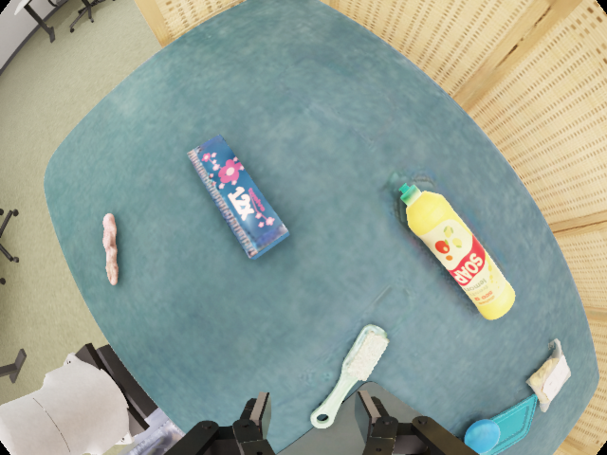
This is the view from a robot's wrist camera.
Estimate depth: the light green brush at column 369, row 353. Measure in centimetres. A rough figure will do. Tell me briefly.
28 centimetres or so.

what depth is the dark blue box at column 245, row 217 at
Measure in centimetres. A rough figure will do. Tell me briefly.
It's 29 centimetres away.

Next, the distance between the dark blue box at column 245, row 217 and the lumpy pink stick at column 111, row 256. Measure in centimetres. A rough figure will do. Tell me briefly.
Close to 22 centimetres.

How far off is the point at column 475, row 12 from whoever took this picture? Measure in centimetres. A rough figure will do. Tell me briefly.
The depth is 31 centimetres.

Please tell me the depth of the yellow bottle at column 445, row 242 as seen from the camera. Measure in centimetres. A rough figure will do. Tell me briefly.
I'd estimate 27 centimetres.

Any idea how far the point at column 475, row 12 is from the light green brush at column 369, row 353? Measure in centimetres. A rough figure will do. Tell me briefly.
They're about 66 centimetres apart.

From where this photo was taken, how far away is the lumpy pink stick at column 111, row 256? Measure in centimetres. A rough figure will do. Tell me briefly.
About 30 centimetres.

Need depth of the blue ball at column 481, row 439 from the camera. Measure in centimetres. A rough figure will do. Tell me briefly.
Approximately 23 centimetres.

